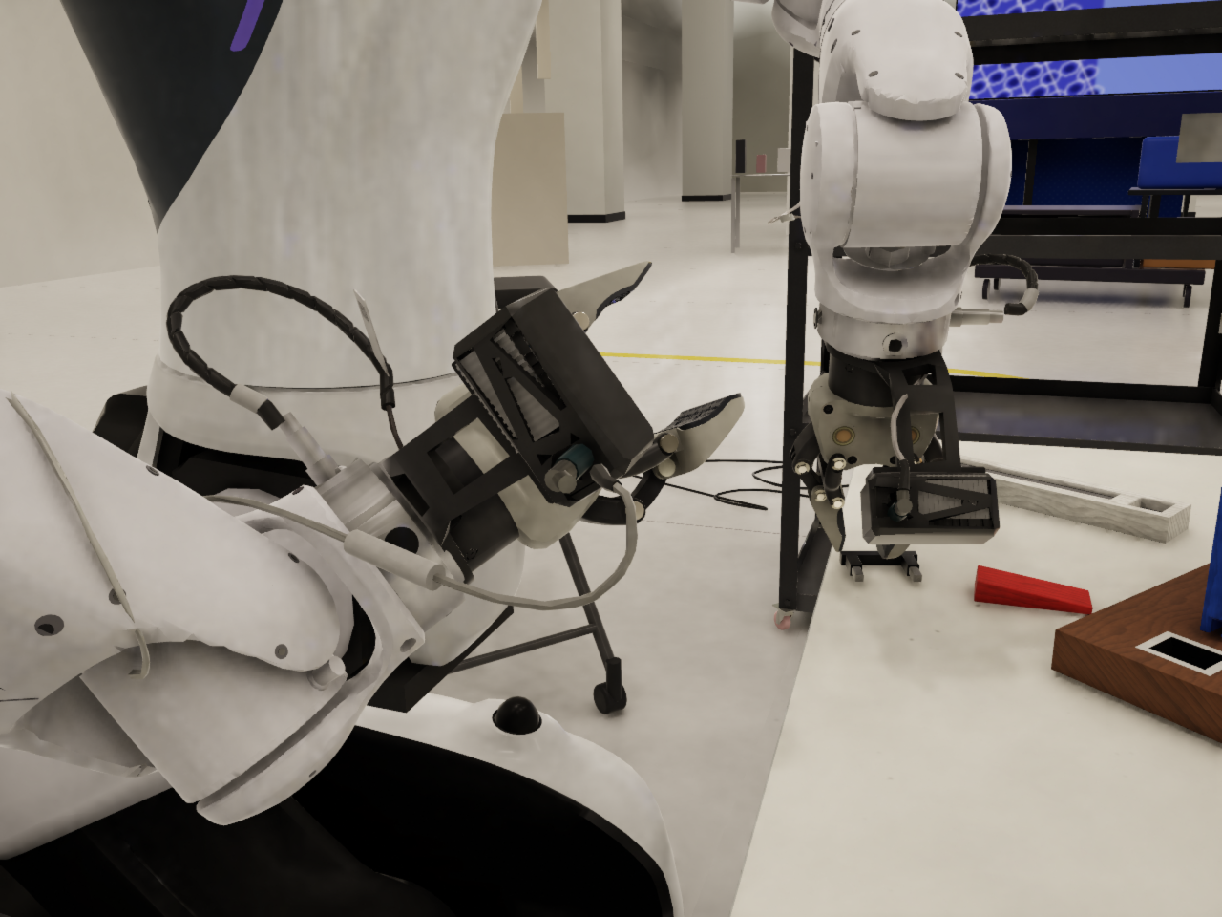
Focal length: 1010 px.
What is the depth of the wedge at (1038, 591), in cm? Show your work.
Actual span ~ 7.0 cm
Edge pixels: (974, 583), (1091, 599)
Span in pixels = sqrt((1091 - 974)**2 + (599 - 583)**2) = 118 px
Distance = focal length * actual span / span in pixels = 1010 * 7.0 / 118 = 59.9 cm
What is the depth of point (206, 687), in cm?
36.2
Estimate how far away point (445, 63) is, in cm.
57.0
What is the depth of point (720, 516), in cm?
261.1
